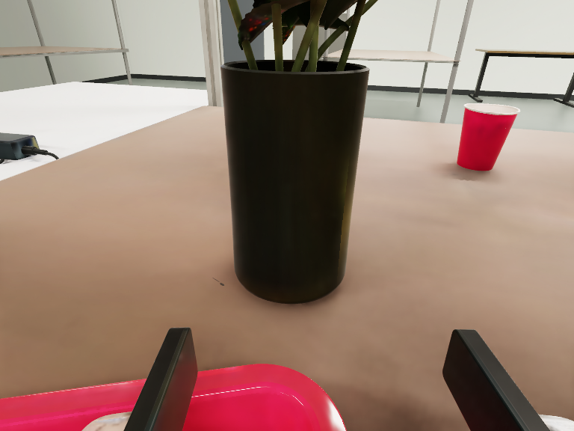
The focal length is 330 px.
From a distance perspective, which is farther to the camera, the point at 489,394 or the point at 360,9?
the point at 360,9

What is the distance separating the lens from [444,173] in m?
0.493

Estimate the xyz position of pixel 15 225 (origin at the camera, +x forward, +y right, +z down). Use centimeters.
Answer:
(34.5, -28.2, 1.0)

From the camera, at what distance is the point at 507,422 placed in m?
0.081

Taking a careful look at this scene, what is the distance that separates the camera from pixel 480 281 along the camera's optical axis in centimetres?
27.7

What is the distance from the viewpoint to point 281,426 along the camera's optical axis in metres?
0.158

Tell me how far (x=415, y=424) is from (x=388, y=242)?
7.01 inches

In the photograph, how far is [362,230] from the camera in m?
0.346

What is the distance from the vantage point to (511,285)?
0.274 m

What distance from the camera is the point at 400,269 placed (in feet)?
0.954

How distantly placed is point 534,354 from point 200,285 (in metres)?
0.238

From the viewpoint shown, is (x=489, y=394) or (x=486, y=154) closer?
(x=489, y=394)

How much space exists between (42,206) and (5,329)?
0.201 meters

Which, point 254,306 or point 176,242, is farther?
point 176,242

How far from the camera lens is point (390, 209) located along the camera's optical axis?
389 mm

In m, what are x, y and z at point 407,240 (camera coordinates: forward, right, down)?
(0.331, 0.120, 0.025)

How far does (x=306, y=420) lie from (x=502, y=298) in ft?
0.647

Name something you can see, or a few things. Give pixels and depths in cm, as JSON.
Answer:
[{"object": "black vase", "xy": [298, 233], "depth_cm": 21.8}, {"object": "red cup", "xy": [478, 138], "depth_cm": 48.5}]
